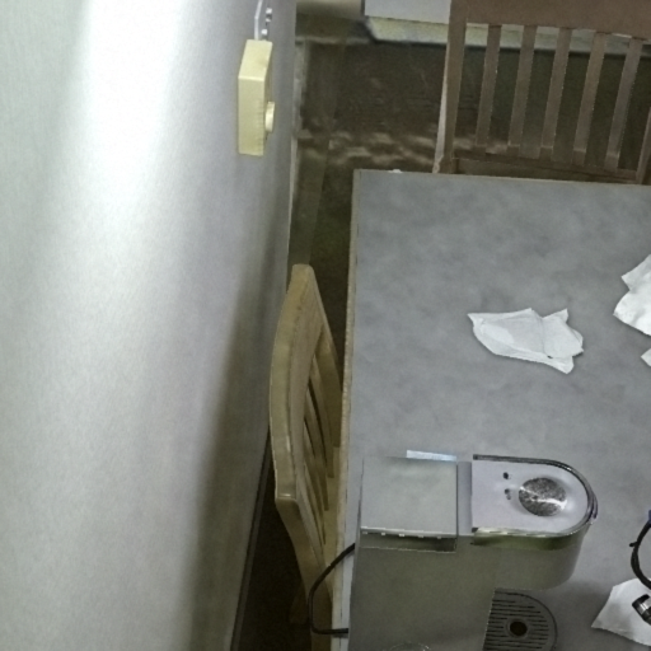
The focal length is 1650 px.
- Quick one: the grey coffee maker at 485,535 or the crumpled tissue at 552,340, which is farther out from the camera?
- The crumpled tissue
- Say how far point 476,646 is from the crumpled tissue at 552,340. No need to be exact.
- Roughly 59 cm
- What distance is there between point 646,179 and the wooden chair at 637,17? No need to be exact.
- Roughly 32 cm
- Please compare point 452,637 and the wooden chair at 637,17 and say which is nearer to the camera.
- Point 452,637
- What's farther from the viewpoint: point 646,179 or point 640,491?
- Point 646,179
